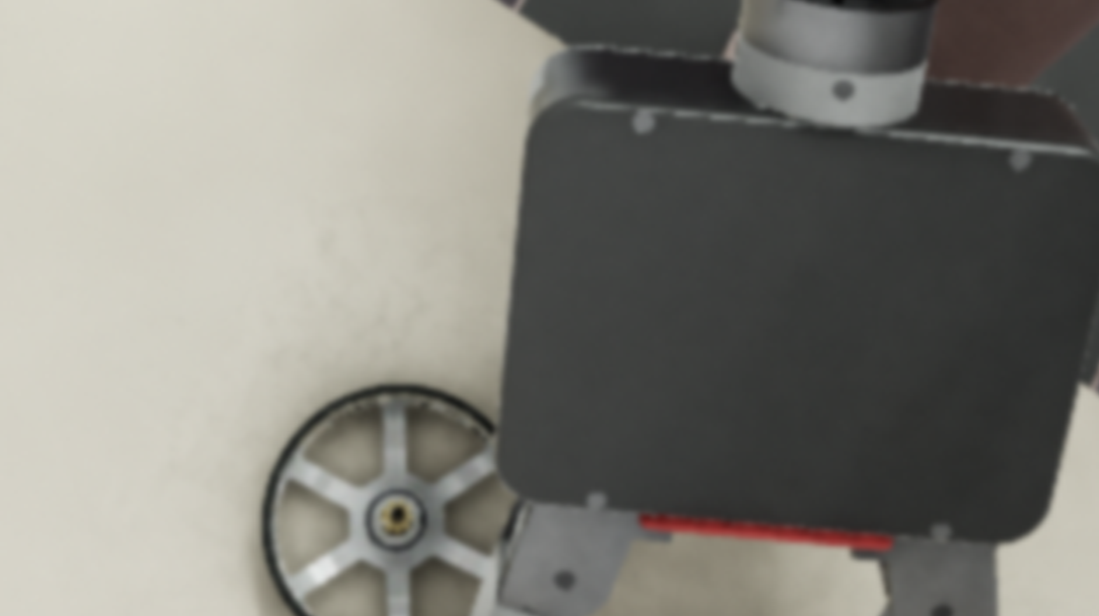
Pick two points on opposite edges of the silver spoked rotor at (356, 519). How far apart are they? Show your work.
Physical size ≈ 6.0 cm
Opposite edges: (262, 514), (444, 524)
Size in pixels = √((444 - 262)² + (524 - 514)²) = 182 px
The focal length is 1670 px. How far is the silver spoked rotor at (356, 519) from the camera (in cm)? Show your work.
Depth = focal length · physical size / size in pixels = 1670 · 6.0 / 182 = 55.1 cm
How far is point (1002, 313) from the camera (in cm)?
40.9
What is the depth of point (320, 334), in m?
0.572
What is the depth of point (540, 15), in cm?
121.2
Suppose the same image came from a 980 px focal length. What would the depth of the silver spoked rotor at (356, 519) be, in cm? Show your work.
Depth = focal length · physical size / size in pixels = 980 · 6.0 / 182 = 32.3 cm
